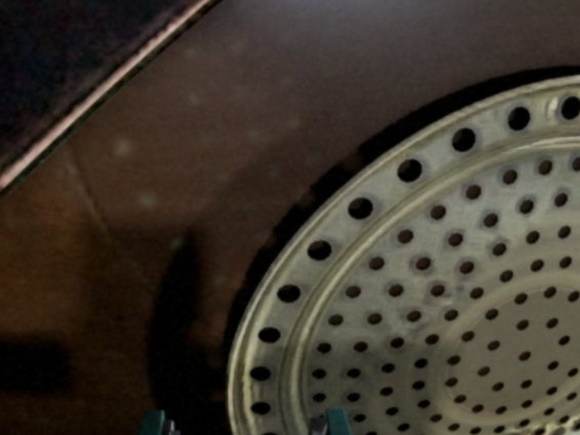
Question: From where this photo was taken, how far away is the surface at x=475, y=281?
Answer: Estimated at 14.9 centimetres.

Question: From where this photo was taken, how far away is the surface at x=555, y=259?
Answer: Estimated at 14.9 centimetres.

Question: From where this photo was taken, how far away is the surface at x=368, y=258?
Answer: Estimated at 14.3 centimetres.

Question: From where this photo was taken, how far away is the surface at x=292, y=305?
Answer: Estimated at 14.2 centimetres.

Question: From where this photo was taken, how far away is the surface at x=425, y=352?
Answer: Estimated at 16.0 centimetres.

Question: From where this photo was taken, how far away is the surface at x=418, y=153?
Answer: Estimated at 12.5 centimetres.

